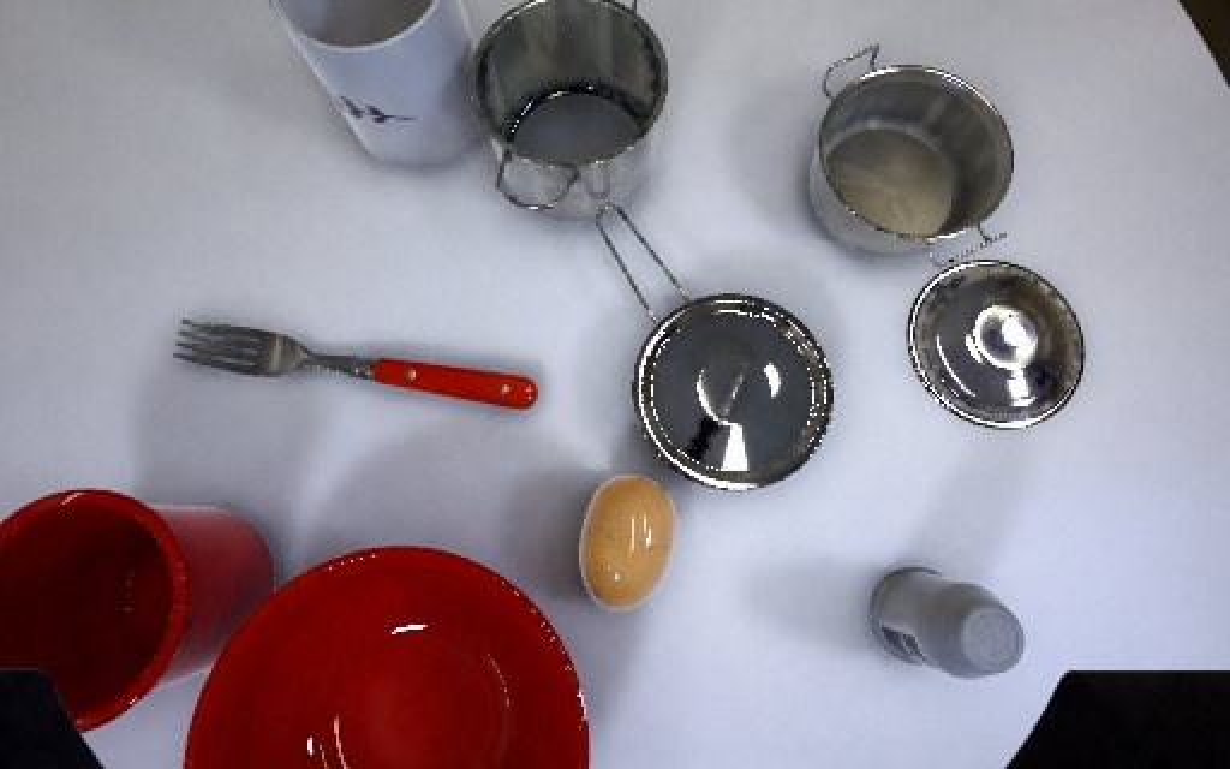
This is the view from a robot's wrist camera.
Width-wise, the grey shaker at pixel (914, 626) comes in at 4 centimeters.
Taking depth into account, the silver lid at pixel (986, 323) and the grey shaker at pixel (914, 626) are 16 centimeters apart.
In the real world, the longest dimension of the grey shaker at pixel (914, 626) is about 7 centimeters.
From the image, the width of the silver lid at pixel (986, 323) is estimated at 10 centimeters.
Between the fork at pixel (524, 390) and the light brown egg at pixel (613, 582), the one that lies farther from the camera is the fork.
In this image, the depth of the lid at pixel (736, 376) is roughly 32 centimeters.
The camera is separated from the shallow silver pot at pixel (909, 133) by 38 centimeters.
The width of the light brown egg at pixel (613, 582) is 4 centimeters.
